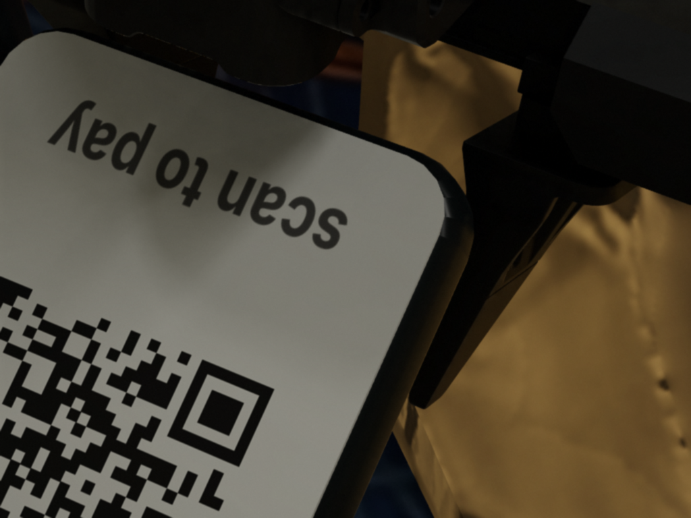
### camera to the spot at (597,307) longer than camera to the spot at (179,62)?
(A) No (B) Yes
(B) Yes

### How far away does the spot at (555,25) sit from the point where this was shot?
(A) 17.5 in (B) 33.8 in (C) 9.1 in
(A) 17.5 in

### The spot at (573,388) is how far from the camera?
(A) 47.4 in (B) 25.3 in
(B) 25.3 in

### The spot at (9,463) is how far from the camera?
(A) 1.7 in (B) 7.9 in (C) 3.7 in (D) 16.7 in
(D) 16.7 in

